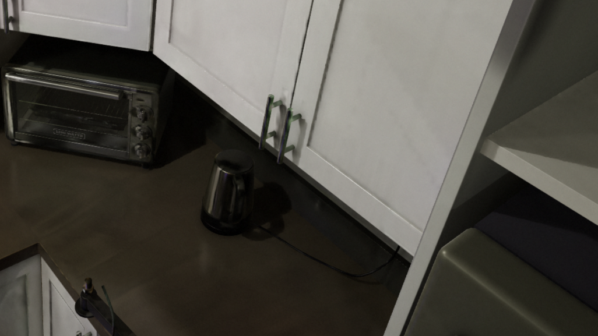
Please work out how wide the kettle at (226,177) is. Use m. -> 0.12
Camera distance of the steel electric kettle at (228,229) in m? -> 1.73
Compute the depth of the kettle at (226,177) in camera coordinates. Use m. -> 1.66
how big is the kettle at (226,177) lengthwise
Use m. -> 0.18
